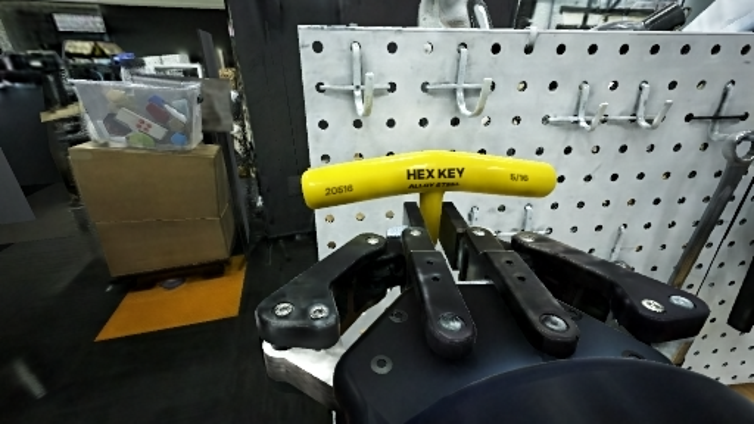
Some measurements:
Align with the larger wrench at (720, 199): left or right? Right.
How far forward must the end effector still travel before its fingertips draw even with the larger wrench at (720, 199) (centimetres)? 7.3 cm.
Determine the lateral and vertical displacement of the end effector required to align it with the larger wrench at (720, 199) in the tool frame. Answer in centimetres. Right: 26.1 cm, down: 2.0 cm.
